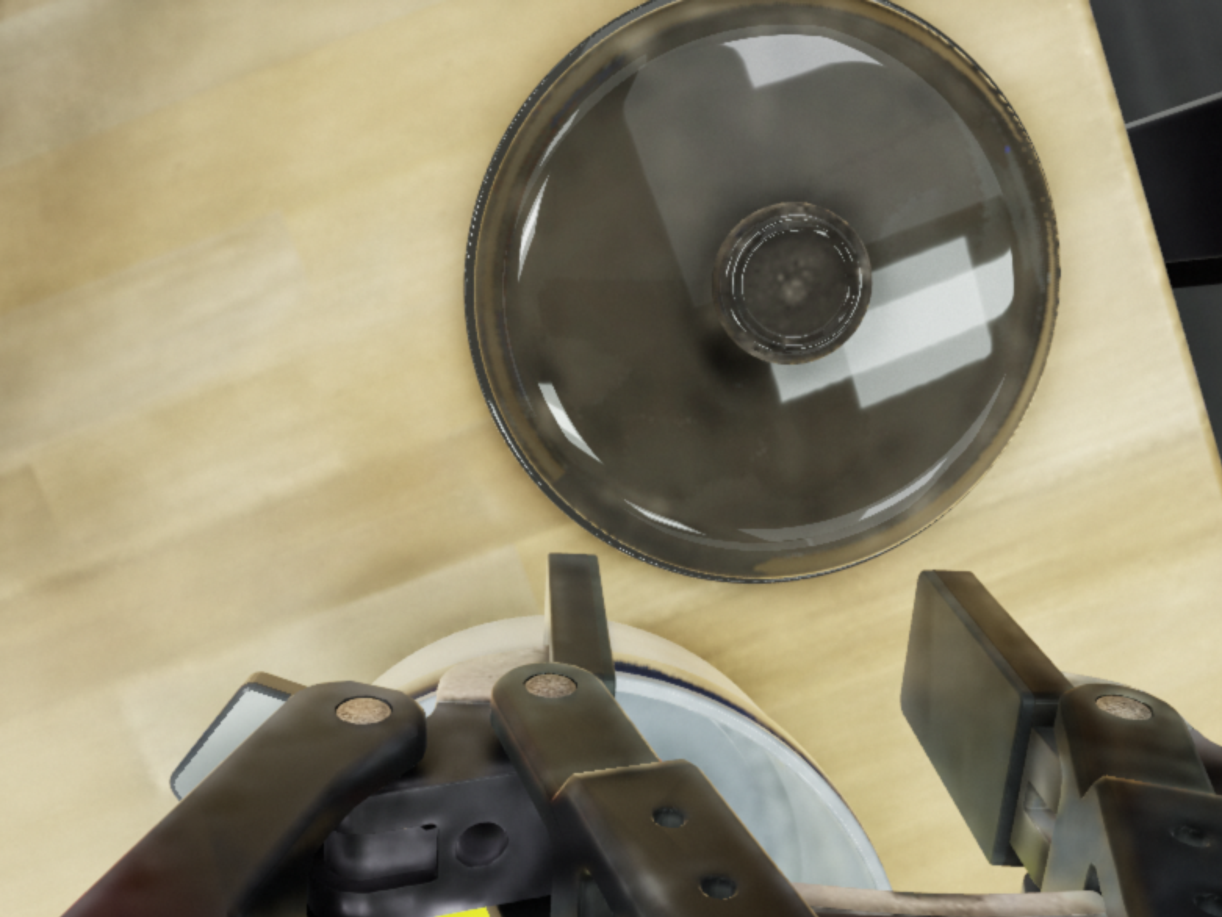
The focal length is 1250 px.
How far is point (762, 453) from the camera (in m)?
0.251
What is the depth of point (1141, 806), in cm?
10.1
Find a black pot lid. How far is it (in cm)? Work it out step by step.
Pixel: (798, 377)
Edges: (463, 291), (1060, 291)
Size in pixels = 1060 - 463 = 597 px
Physical size ≈ 12.0 cm
Distance from the camera = focal length · physical size / size in pixels = 1250 · 12.0 / 597 = 25.1 cm
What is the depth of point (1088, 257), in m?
0.265
